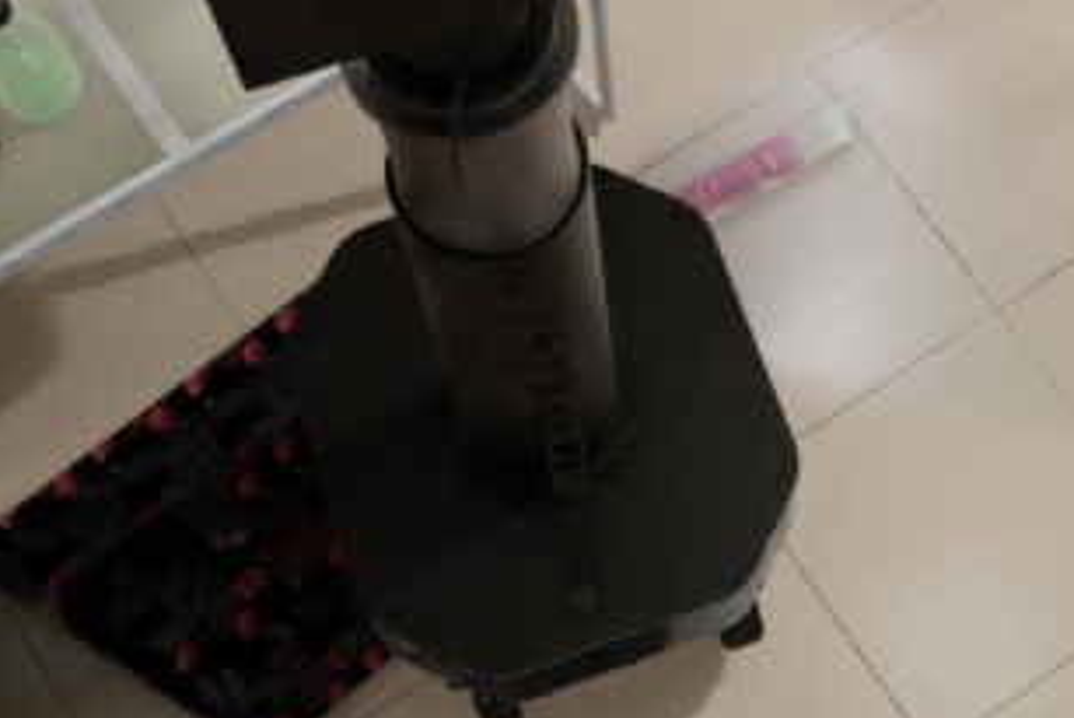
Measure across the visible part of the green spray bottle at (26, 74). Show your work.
Physical span ≈ 7.9 cm
Opposite edges: (0, 101), (62, 39)
Span in pixels = sqrt((62 - 0)^2 + (101 - 39)^2) = 88 px
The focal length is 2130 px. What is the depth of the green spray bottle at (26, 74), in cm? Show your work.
Depth = focal length * physical span / span in pixels = 2130 * 7.9 / 88 = 191.2 cm
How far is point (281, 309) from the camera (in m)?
2.64
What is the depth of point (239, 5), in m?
1.15
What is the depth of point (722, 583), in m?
2.14
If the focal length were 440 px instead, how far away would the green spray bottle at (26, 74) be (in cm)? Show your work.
Depth = focal length * physical span / span in pixels = 440 * 7.9 / 88 = 39.5 cm
